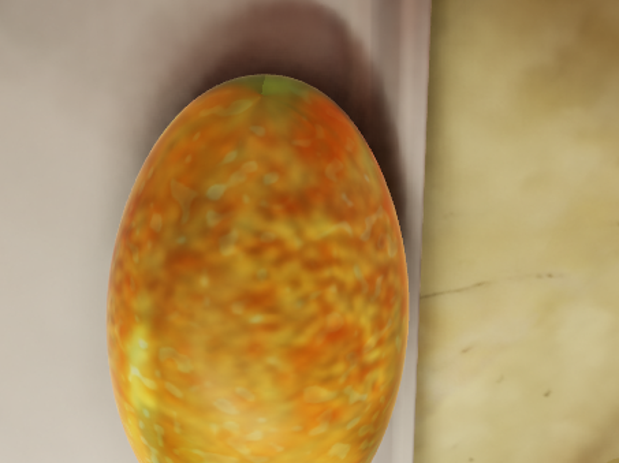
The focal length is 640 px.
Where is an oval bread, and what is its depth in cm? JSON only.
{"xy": [242, 238], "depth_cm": 11.0}
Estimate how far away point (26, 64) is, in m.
0.134
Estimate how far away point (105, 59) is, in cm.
13.4
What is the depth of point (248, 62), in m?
0.134
